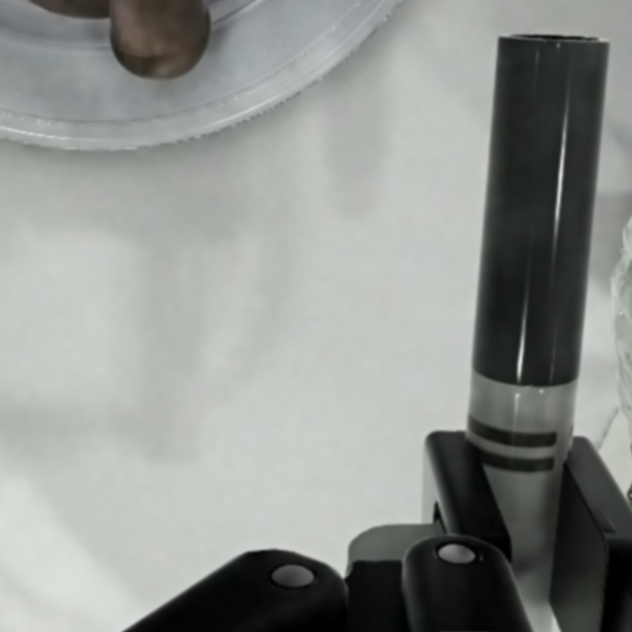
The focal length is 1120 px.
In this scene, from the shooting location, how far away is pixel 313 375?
0.308 metres

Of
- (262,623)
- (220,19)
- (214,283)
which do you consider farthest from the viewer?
(214,283)

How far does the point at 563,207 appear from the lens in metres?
0.144

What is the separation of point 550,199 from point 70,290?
18.5cm

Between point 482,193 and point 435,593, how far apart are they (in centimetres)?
18.9

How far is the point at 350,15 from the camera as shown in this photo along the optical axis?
0.879 feet

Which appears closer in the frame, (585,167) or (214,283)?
(585,167)

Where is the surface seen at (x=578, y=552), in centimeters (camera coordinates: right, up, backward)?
(3.4, -3.1, -14.7)

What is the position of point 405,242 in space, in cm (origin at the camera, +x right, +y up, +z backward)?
(2.4, 2.0, -29.7)

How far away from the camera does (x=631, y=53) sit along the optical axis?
0.282 m

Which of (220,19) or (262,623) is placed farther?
(220,19)

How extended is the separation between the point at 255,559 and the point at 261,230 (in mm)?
181

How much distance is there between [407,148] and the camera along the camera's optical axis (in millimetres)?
290

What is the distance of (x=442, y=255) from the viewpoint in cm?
29.8

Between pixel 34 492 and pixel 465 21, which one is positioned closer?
pixel 465 21

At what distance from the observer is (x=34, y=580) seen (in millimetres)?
327

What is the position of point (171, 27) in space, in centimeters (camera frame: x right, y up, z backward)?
(-3.2, 6.4, -24.9)

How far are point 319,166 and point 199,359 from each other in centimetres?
6.2

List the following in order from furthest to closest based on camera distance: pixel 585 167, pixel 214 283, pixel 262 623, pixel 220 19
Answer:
1. pixel 214 283
2. pixel 220 19
3. pixel 585 167
4. pixel 262 623

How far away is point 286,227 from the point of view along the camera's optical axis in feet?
0.971

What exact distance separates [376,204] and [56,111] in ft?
0.276

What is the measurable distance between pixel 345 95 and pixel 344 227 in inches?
1.35

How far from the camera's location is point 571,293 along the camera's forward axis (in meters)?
0.148
